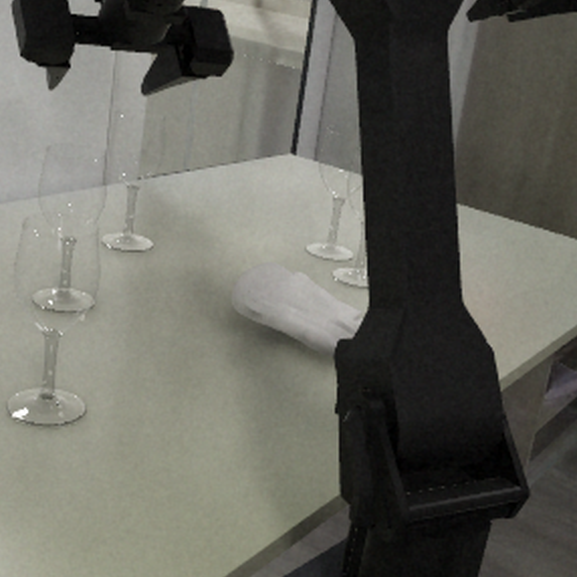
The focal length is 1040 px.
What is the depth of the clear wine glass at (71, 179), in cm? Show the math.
True size ≈ 5.5 cm
Edge pixels: (40, 175), (106, 185)
Size in the image = sqrt((106 - 40)^2 + (185 - 175)^2) = 67 px
Distance from the camera = focal length * true size / size in the image = 1040 * 5.5 / 67 = 85.4 cm
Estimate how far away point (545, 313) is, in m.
1.100
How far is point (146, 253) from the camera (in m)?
1.085
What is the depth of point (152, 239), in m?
1.131
